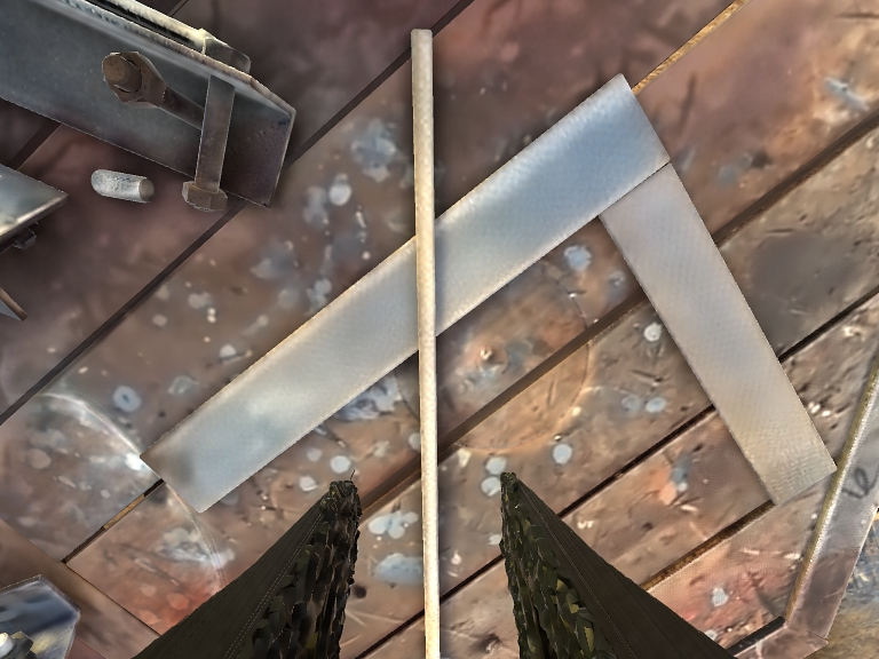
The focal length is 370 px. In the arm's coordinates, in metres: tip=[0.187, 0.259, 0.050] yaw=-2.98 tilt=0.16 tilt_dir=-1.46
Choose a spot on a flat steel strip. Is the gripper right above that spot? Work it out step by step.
Flat steel strip: pixel (290, 396)
Where the gripper would land: (427, 380)
Offset right in the image ≈ -0.066 m
Offset up in the image ≈ -0.007 m
Image right, in the arm's axes = (cos(yaw), sin(yaw)) = (cos(-2.98), sin(-2.98)) = (-0.987, -0.161)
Image up, in the arm's axes = (-sin(yaw), cos(yaw)) = (0.161, -0.987)
Move = offset right × image right + offset up × image up = -0.066 × (-0.987, -0.161) + (-0.007) × (0.161, -0.987) = (0.064, 0.018) m
Goal = tip + move = (0.187, 0.259) + (0.064, 0.018) = (0.251, 0.277) m
Length of the move = √(0.064² + 0.018²) = 0.066 m
Lined up (within 0.02 m)? 0.066 ≥ 0.02, so no
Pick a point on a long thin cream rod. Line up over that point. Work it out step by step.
Long thin cream rod: pixel (422, 130)
Where the gripper would land: (427, 380)
Offset right in the image ≈ 0.000 m
Offset up in the image ≈ 0.107 m
Image right, in the arm's axes = (cos(yaw), sin(yaw)) = (cos(-2.98), sin(-2.98)) = (-0.987, -0.161)
Image up, in the arm's axes = (-sin(yaw), cos(yaw)) = (0.161, -0.987)
Move = offset right × image right + offset up × image up = 0.000 × (-0.987, -0.161) + 0.107 × (0.161, -0.987) = (0.017, -0.106) m
Goal = tip + move = (0.187, 0.259) + (0.017, -0.106) = (0.204, 0.153) m
Length of the move = √(0.017² + (-0.106)²) = 0.107 m
Already lined up (within 0.02 m)? 0.107 ≥ 0.02, so no
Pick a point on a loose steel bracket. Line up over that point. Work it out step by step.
Loose steel bracket: pixel (219, 117)
Where the gripper would land: (427, 380)
Offset right in the image ≈ -0.071 m
Offset up in the image ≈ 0.107 m
Image right, in the arm's axes = (cos(yaw), sin(yaw)) = (cos(-2.98), sin(-2.98)) = (-0.987, -0.161)
Image up, in the arm's axes = (-sin(yaw), cos(yaw)) = (0.161, -0.987)
Move = offset right × image right + offset up × image up = -0.071 × (-0.987, -0.161) + 0.107 × (0.161, -0.987) = (0.087, -0.094) m
Goal = tip + move = (0.187, 0.259) + (0.087, -0.094) = (0.274, 0.165) m
Length of the move = √(0.087² + (-0.094)²) = 0.128 m
Already lined up (within 0.02 m)? 0.128 ≥ 0.02, so no
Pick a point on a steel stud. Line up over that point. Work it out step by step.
Steel stud: pixel (125, 183)
Where the gripper would land: (427, 380)
Offset right in the image ≈ -0.120 m
Offset up in the image ≈ 0.088 m
Image right, in the arm's axes = (cos(yaw), sin(yaw)) = (cos(-2.98), sin(-2.98)) = (-0.987, -0.161)
Image up, in the arm's axes = (-sin(yaw), cos(yaw)) = (0.161, -0.987)
Move = offset right × image right + offset up × image up = -0.120 × (-0.987, -0.161) + 0.088 × (0.161, -0.987) = (0.133, -0.068) m
Goal = tip + move = (0.187, 0.259) + (0.133, -0.068) = (0.320, 0.191) m
Length of the move = √(0.133² + (-0.068)²) = 0.149 m
Already lined up (within 0.02 m)? 0.149 ≥ 0.02, so no
